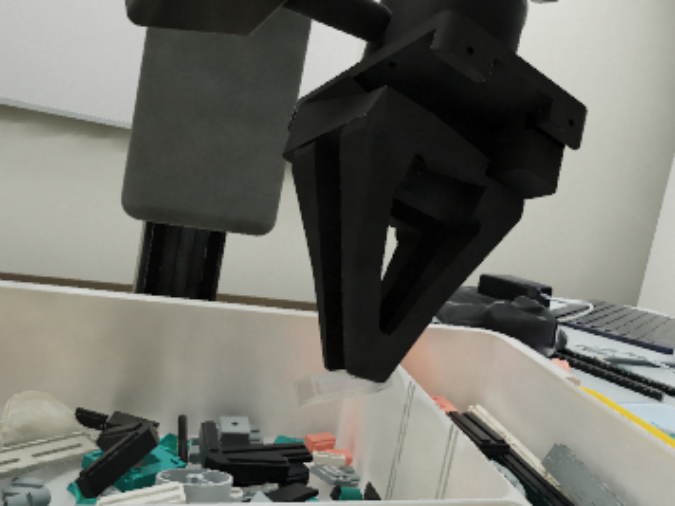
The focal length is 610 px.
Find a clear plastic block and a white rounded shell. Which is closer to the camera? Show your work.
Clear plastic block: pixel (325, 391), depth ≈ 18.2 cm
White rounded shell: pixel (50, 415), depth ≈ 29.9 cm
Depths: 18.2 < 29.9
Answer: clear plastic block
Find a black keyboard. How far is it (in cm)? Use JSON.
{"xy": [658, 332], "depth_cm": 91.6}
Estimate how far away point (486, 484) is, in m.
0.22
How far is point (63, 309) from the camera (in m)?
0.31
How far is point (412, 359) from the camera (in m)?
0.39
